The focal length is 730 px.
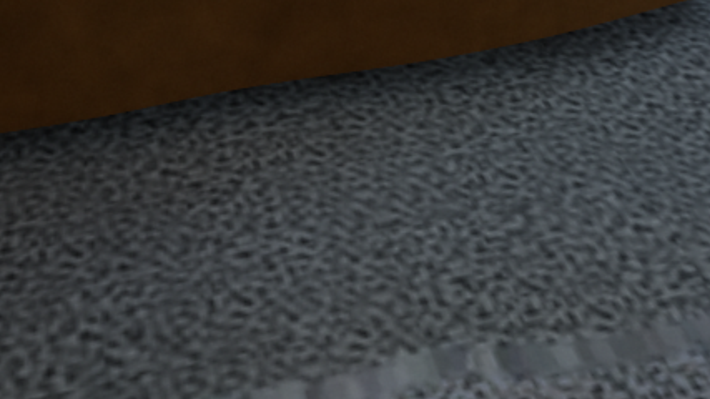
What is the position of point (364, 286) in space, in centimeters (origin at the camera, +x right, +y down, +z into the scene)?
(0.2, 2.2, 18.5)

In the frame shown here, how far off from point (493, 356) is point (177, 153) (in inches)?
3.93

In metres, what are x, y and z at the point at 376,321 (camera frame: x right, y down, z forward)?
(0.005, 0.029, 0.180)

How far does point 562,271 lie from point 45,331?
12.9 cm

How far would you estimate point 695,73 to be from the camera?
242mm

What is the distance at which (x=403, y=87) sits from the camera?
22.7cm

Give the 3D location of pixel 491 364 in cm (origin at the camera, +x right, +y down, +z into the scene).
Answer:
(3.1, 3.8, 17.7)

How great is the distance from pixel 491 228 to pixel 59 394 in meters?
0.12

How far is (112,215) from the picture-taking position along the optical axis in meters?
0.19

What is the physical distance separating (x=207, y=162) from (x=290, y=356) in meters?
0.06

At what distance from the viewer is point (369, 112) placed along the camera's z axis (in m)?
0.22

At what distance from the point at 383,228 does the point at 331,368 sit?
42 mm

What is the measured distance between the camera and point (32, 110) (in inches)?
7.34

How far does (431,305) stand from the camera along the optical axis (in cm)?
18.4

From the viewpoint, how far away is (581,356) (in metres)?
0.18

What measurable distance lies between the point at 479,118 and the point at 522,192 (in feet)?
0.09

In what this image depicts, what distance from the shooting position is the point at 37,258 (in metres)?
0.18

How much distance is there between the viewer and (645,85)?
23.7cm
